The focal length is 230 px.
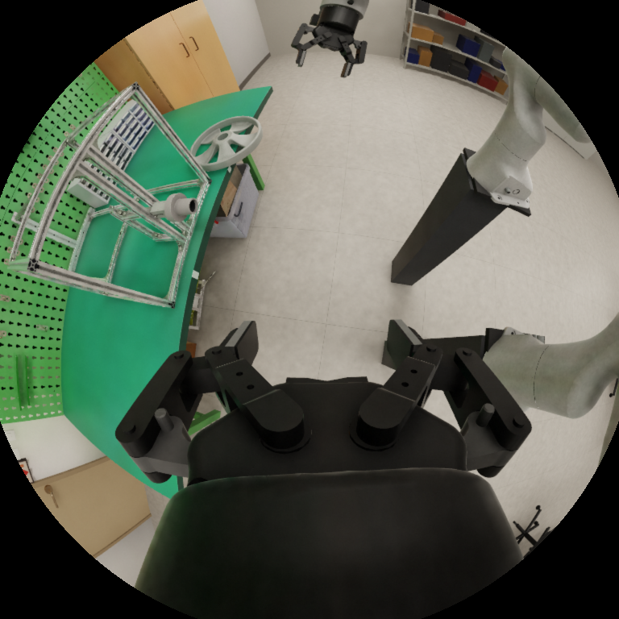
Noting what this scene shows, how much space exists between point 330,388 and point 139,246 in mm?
868

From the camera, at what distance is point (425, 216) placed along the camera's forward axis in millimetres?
764

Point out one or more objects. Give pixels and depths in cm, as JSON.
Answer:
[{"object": "tub", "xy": [230, 230], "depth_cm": 135.6}, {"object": "gray wheel", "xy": [233, 137], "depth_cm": 61.2}]

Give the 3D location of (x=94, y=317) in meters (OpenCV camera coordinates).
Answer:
(-0.867, 0.031, 0.623)

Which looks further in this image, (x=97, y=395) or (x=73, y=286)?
(x=97, y=395)

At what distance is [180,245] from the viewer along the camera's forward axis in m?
0.578

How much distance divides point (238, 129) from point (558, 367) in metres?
1.089

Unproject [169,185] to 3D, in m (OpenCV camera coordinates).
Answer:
(-0.512, -0.453, 0.634)

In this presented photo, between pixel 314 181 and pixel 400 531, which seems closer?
pixel 400 531

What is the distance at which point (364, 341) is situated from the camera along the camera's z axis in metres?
1.305

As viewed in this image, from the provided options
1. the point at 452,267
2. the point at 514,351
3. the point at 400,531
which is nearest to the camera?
the point at 400,531

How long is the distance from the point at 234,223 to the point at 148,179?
0.625 metres

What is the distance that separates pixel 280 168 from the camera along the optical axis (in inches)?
61.20

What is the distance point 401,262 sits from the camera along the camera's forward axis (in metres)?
1.105

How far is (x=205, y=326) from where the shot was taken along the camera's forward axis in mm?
1426

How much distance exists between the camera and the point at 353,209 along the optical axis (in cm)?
143.3

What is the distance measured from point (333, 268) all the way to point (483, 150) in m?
1.096

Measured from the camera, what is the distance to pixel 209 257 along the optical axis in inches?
59.02
